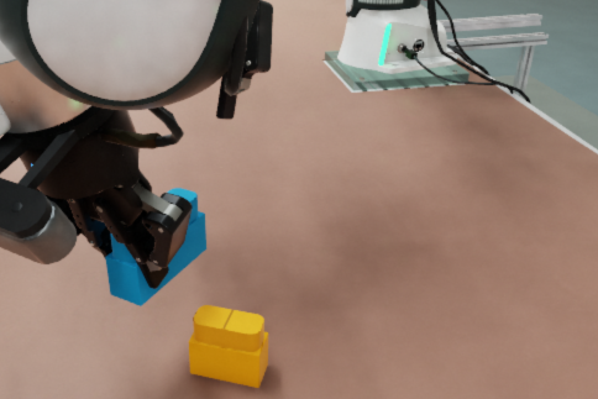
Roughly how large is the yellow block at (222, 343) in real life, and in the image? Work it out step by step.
True size: about 6.8 cm
Edge pixels: (190, 338), (267, 352)
Apparent size = sqrt((267 - 190)^2 + (352 - 338)^2) = 78 px
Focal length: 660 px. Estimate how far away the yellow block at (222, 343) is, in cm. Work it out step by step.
Depth = focal length * true size / apparent size = 660 * 6.8 / 78 = 57.5 cm
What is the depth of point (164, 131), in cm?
105.0
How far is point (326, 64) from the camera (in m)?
1.342
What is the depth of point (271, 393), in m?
0.563
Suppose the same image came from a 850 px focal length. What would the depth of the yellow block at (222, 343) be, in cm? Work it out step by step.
Depth = focal length * true size / apparent size = 850 * 6.8 / 78 = 74.1 cm
